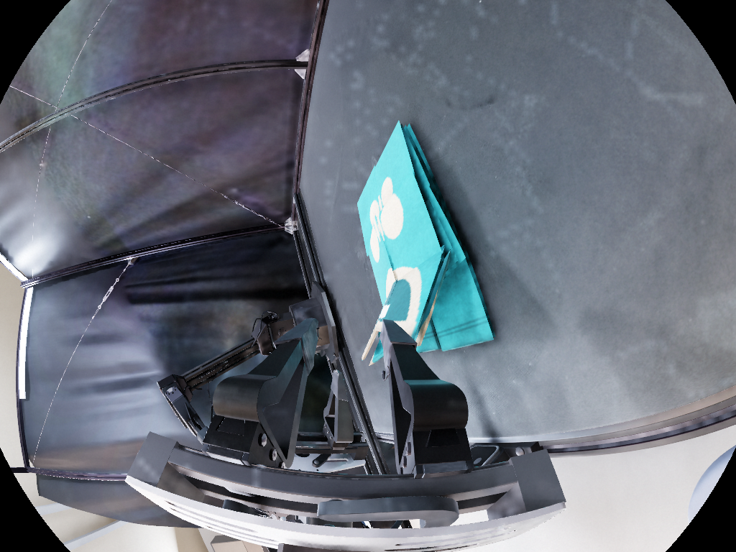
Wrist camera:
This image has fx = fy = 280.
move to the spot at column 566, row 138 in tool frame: 121 millimetres to the right, 115 millimetres up and 7 millimetres forward
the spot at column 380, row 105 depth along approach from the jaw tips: 224 millimetres
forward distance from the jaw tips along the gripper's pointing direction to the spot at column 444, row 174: 109 millimetres
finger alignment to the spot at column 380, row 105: 25 millimetres to the right and 151 millimetres up
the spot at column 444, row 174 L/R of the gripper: right
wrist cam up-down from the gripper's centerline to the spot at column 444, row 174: 76 millimetres up
